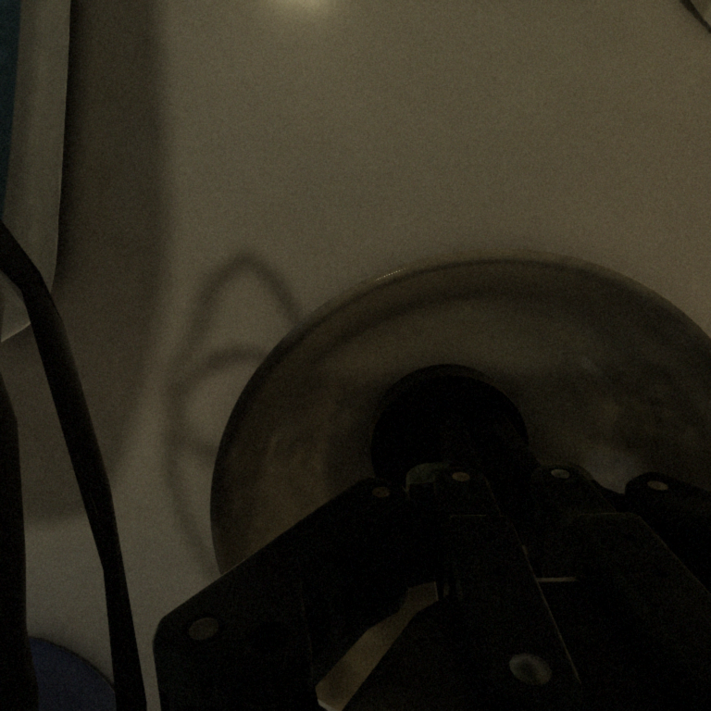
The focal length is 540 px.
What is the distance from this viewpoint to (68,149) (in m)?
0.17

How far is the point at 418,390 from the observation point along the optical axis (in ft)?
0.54

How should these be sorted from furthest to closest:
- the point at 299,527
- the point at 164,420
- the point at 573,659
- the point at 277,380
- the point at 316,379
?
the point at 164,420
the point at 316,379
the point at 277,380
the point at 299,527
the point at 573,659

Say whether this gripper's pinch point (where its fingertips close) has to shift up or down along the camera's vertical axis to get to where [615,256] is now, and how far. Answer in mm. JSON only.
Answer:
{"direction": "up", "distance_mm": 59}

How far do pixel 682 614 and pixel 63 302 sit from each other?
18.2 centimetres

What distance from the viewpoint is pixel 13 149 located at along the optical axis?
5.51 inches

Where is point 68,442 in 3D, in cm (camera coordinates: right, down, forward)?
(-2.9, 0.9, 5.4)

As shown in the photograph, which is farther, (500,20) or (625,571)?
(500,20)

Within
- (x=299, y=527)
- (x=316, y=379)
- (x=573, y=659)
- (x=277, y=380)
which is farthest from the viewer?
(x=316, y=379)

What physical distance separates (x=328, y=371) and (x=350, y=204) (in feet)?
0.17

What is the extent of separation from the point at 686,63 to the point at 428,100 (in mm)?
74

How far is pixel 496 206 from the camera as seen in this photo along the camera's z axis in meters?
0.17

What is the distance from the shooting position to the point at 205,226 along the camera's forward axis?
17.0 cm

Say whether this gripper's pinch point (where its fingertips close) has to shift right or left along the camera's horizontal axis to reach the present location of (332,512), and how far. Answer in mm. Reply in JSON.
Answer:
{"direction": "left", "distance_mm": 40}

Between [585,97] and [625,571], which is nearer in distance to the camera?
[625,571]

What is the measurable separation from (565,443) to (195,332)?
0.418 feet

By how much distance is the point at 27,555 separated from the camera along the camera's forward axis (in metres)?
0.20

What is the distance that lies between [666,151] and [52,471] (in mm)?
227

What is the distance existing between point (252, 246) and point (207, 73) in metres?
0.05

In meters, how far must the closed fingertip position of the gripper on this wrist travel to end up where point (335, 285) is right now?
0.07

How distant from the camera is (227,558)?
0.14 metres

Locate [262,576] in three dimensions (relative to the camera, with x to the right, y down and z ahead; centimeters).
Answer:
(-1.6, 3.7, 9.1)

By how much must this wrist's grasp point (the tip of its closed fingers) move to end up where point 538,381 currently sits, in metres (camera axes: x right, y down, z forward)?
(0.023, -0.019, 0.007)

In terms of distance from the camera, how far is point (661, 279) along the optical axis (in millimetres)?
173

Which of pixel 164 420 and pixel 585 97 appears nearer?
pixel 585 97

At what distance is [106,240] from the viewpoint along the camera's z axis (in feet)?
0.56

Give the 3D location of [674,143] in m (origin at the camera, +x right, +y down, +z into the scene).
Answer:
(0.095, -0.063, 0.162)
